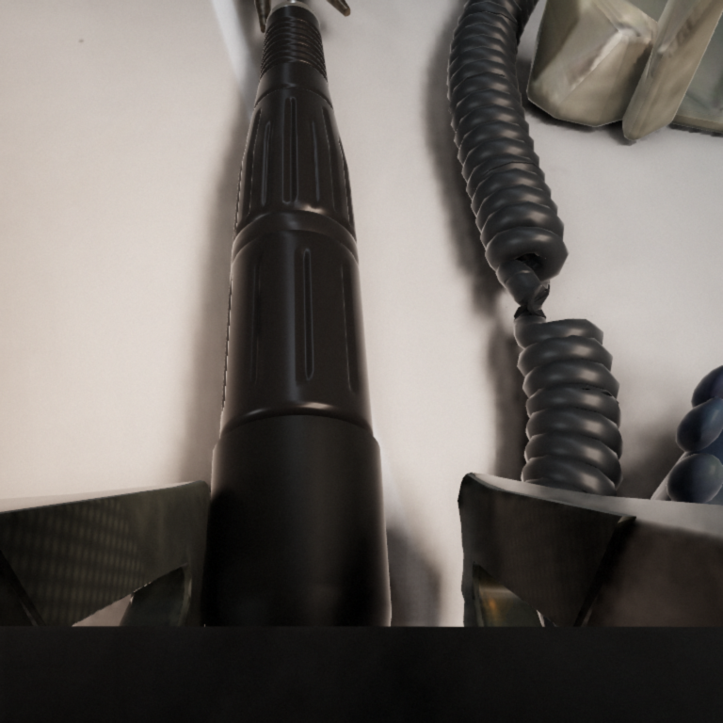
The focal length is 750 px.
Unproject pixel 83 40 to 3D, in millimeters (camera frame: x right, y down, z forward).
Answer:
(-69, -80, 187)

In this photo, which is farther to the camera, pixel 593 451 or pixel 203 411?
pixel 203 411

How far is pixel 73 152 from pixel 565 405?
12.0 cm

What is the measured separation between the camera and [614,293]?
145mm

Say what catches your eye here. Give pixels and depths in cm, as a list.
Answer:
- black micromotor handpiece (323, 505): 9.7 cm
- coiled dark grey cord (556, 449): 11.4 cm

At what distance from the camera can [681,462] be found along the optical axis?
0.101 m

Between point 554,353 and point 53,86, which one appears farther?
point 53,86

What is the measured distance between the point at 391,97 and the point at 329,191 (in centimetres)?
5.5

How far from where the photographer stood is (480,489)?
8.7 centimetres

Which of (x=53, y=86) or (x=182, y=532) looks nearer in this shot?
(x=182, y=532)

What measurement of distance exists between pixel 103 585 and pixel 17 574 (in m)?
0.016

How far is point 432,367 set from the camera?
0.449ft

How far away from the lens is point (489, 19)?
16.7cm

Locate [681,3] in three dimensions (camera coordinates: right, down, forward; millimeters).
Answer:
(61, -68, 144)

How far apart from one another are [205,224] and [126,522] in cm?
9.6

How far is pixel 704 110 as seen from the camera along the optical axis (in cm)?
16.4

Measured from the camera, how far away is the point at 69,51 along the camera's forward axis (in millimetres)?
185

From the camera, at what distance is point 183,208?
0.158m
